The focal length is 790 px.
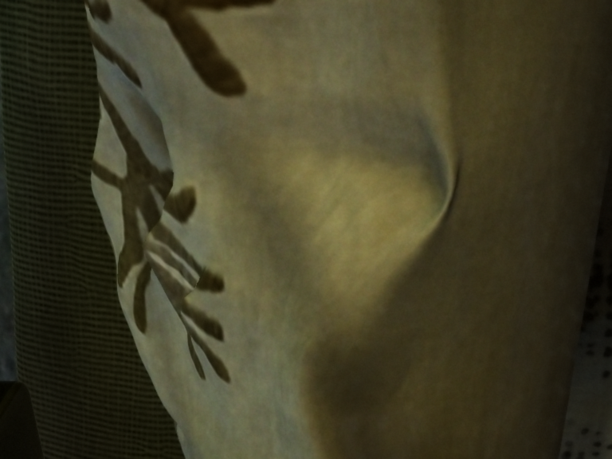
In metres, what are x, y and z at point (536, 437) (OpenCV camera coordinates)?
(0.045, 0.040, 0.151)

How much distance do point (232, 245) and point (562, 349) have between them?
75mm

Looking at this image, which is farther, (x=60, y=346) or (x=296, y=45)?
(x=60, y=346)

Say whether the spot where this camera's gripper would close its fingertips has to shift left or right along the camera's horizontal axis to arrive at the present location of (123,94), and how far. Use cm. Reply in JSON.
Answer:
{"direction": "left", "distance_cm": 3.4}

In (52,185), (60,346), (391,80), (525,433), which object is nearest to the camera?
(391,80)

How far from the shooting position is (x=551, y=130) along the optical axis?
11.8 cm

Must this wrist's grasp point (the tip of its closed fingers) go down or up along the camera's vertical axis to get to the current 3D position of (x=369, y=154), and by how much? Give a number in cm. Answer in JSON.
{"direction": "up", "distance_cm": 3.5}

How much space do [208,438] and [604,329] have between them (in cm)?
25.5

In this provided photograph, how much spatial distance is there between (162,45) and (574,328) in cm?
10.2

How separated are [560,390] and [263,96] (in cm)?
9.4

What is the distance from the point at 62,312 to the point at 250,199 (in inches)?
20.19

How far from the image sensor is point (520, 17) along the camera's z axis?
0.106 meters

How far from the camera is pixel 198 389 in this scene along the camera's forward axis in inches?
5.72

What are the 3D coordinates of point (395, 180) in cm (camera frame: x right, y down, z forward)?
(1.3, -0.7, 10.9)

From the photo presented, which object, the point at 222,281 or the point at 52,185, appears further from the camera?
the point at 52,185

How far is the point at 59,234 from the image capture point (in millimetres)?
571

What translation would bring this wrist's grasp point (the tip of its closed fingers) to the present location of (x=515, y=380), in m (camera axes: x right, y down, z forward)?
(0.032, 0.001, 0.011)

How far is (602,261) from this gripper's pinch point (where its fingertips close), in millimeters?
249

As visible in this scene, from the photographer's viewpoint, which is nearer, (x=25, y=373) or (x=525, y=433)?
(x=525, y=433)

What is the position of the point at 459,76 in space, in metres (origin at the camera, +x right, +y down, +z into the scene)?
(0.020, -0.020, 0.102)

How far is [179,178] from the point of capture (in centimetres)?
11.8

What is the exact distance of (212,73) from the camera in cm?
10.6

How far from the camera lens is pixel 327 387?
109mm

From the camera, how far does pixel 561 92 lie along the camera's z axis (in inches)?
4.61

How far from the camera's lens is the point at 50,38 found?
0.523m

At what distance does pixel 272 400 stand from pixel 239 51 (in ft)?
0.169

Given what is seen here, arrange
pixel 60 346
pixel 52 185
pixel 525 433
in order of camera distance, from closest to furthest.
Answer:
pixel 525 433
pixel 52 185
pixel 60 346
